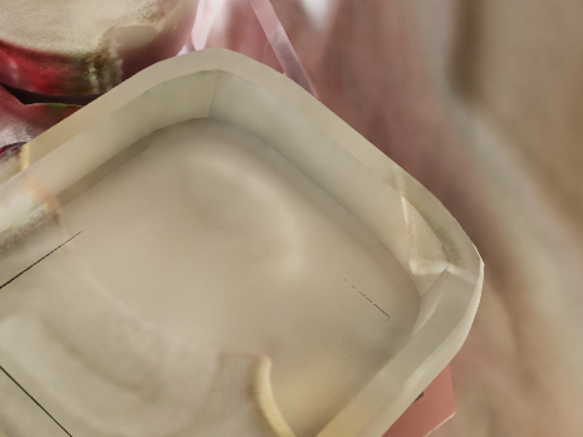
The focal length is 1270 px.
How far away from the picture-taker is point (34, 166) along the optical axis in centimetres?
25.9

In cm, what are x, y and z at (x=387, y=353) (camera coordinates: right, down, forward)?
(2.0, 2.8, 26.9)

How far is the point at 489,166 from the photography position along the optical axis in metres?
0.298

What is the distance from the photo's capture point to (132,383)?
0.824ft

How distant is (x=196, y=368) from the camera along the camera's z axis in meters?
0.256

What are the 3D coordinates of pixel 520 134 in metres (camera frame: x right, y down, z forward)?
(0.050, -0.019, 0.283)

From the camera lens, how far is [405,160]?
0.336 metres

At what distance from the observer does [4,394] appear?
0.799 feet

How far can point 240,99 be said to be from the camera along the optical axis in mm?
290

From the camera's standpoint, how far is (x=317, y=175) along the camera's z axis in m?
0.289

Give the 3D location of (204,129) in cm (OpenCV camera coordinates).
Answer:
(-2.0, -2.1, 29.6)

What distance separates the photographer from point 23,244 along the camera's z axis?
10.47 inches
